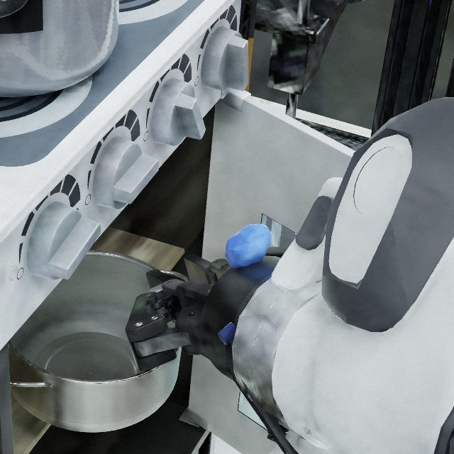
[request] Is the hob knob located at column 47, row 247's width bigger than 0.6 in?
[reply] Yes.
